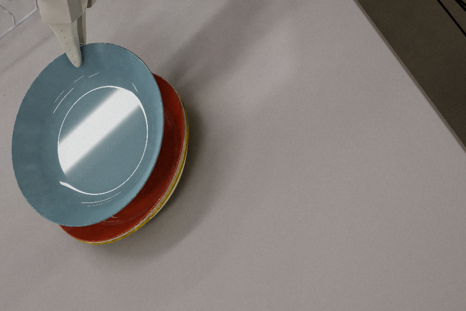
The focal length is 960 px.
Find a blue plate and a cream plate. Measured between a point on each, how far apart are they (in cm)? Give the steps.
Blue plate: at (109, 123), depth: about 104.6 cm
Cream plate: at (179, 165), depth: about 98.9 cm
Offset in the image plane: about 8.9 cm
Depth offset = 104.6 - 98.9 = 5.7 cm
Total distance = sqrt(offset in the image plane^2 + depth offset^2) = sqrt(8.9^2 + 5.7^2) = 10.6 cm
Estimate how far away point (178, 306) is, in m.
0.971
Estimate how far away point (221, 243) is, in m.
0.967
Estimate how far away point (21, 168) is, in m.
1.064
